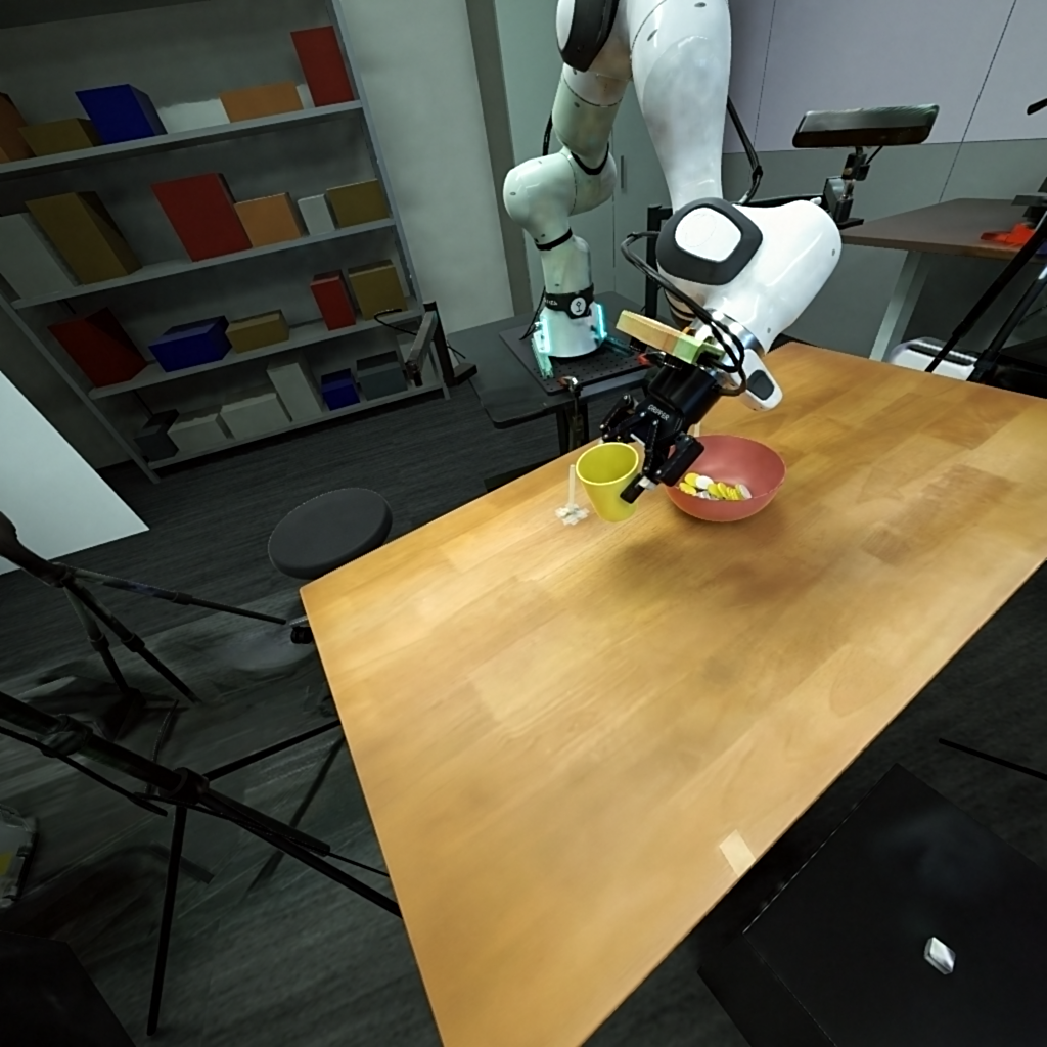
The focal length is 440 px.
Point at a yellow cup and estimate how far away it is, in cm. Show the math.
Position in the image: (593, 469)
Opposite edges: (607, 442), (607, 521)
Size in pixels = 521 − 442 = 79 px
Physical size ≈ 10.1 cm
Distance from the camera = focal length × physical size ÷ size in pixels = 440 × 10.1 ÷ 79 = 56.3 cm
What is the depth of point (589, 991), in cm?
32.3
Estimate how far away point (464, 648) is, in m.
0.559
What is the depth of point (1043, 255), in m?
1.246
